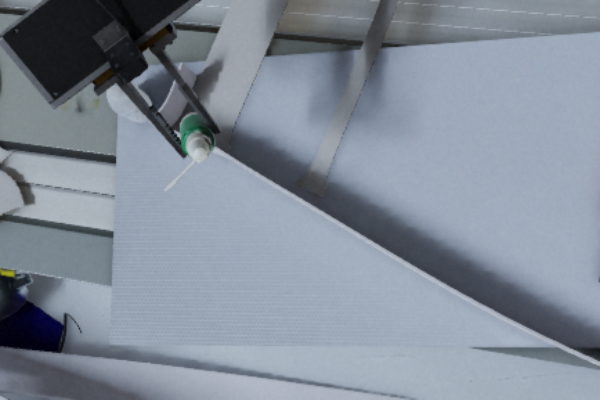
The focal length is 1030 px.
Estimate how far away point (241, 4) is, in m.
1.123
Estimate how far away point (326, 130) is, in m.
1.065
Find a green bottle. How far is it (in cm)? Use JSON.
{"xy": [192, 136], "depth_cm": 90.0}
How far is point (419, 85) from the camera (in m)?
1.052
